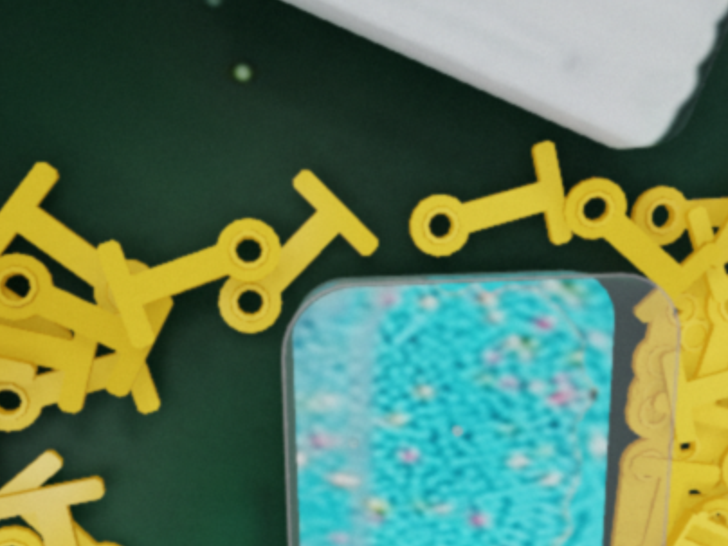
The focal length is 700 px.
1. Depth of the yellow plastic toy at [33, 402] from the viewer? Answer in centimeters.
21.7 centimeters
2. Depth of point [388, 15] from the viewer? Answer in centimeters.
20.3 centimeters
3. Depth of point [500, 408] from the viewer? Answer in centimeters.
23.7 centimeters
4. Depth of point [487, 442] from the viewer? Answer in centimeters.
23.8 centimeters
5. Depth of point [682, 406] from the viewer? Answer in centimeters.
24.9 centimeters
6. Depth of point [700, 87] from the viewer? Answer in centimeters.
22.1 centimeters
